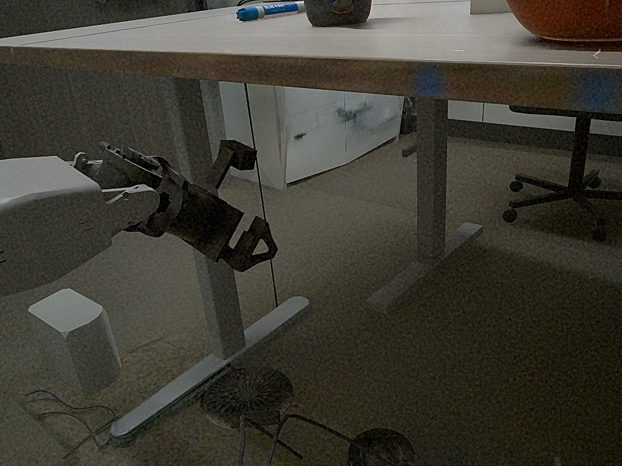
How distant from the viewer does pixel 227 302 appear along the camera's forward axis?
138.9cm

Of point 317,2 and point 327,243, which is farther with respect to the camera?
point 327,243

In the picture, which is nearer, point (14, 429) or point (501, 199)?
point (14, 429)

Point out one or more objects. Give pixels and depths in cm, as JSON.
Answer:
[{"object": "blue white marker", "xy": [265, 11], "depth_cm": 79.9}]

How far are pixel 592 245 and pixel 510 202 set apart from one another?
0.33 meters

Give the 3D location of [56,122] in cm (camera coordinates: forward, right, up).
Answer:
(215.2, -99.3, 43.3)

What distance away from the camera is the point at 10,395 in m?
1.44

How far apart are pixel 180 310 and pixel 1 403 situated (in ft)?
1.76

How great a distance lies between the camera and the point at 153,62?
1.789 feet

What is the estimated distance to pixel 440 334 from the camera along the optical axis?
1.51m

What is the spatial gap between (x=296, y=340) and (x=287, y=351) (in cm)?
5.2

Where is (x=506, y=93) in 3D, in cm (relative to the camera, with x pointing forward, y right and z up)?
(32.3, 11.5, 8.2)

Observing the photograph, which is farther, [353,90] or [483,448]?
[483,448]

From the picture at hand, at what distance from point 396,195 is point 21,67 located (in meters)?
1.57

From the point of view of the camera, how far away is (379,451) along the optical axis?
1162mm

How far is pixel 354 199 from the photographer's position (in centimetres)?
244.8

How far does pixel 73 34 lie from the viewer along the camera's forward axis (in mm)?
849

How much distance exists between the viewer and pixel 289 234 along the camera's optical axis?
85.64 inches
